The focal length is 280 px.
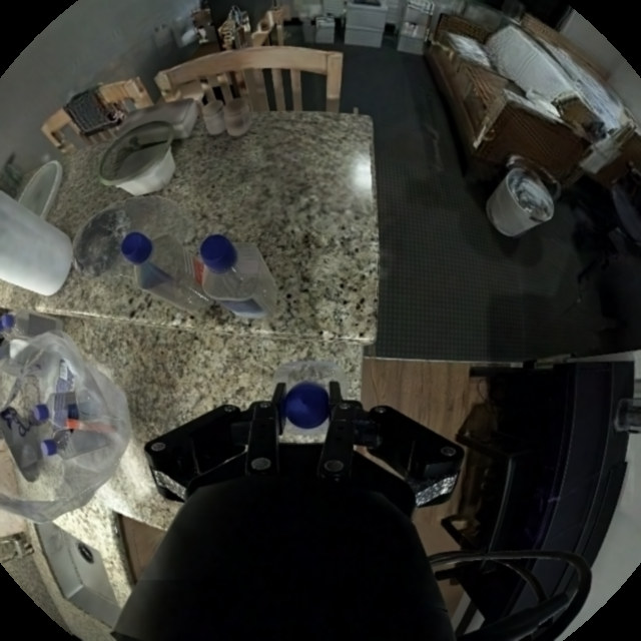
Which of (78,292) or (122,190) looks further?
(122,190)

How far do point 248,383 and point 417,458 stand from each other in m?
0.44

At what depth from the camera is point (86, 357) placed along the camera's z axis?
0.49m

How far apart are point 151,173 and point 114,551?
91.3cm

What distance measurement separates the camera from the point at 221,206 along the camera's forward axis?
0.43 metres

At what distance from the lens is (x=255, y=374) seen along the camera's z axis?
0.50m

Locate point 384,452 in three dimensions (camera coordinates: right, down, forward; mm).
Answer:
(34, 70, 134)

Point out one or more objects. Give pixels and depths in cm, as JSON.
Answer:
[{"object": "clear plastic bottle", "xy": [176, 285], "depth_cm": 29.2}, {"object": "wooden chair", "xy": [259, 59], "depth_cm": 44.0}]

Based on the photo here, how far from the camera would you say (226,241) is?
0.733 feet

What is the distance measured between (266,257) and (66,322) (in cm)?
59.7

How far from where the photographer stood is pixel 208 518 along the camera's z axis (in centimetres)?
4.4

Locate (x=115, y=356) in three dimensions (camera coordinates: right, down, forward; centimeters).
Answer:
(-45.7, 7.9, 49.8)

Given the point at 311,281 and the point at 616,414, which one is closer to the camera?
the point at 311,281

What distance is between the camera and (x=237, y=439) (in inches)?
5.29

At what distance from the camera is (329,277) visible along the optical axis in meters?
0.41

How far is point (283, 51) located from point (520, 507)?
169.1 centimetres

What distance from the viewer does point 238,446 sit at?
0.14m

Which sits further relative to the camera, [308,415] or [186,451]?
[308,415]
